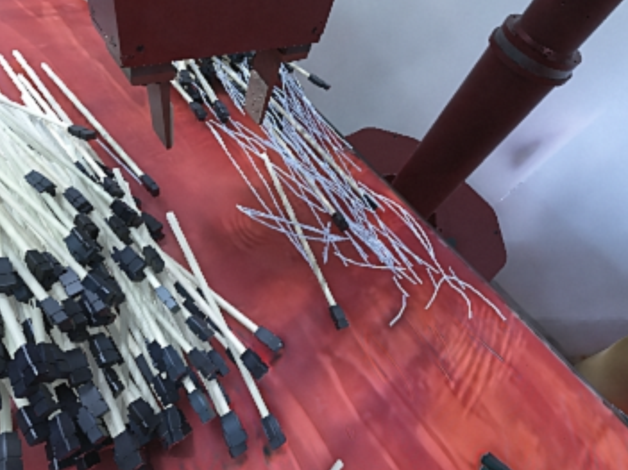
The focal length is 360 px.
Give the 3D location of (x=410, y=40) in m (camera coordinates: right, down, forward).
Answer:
(0.283, -0.575, 1.038)

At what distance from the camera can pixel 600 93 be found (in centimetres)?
78.4

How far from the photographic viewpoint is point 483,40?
0.899 meters

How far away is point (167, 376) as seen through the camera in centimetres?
24.8

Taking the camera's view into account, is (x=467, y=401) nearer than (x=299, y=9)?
No

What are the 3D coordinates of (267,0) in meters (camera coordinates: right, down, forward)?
(-0.027, -0.139, 0.208)

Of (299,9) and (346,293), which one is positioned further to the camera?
(346,293)

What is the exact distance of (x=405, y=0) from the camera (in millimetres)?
995

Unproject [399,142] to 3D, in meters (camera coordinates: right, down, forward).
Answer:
(0.269, -0.294, 1.118)

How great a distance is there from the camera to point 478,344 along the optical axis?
1.138ft

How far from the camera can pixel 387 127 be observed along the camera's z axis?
1.250 metres

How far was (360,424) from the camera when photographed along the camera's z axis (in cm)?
28.2

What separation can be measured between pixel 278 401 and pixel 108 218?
189mm

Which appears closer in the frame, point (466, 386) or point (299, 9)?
point (299, 9)

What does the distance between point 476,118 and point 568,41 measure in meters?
0.162

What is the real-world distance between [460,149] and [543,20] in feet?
0.772

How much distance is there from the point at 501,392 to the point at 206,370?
258mm

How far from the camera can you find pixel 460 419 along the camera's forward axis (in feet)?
1.003

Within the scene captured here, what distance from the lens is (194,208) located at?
1.110 feet

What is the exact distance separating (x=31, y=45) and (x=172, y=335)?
0.373 m

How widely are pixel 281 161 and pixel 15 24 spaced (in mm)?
339
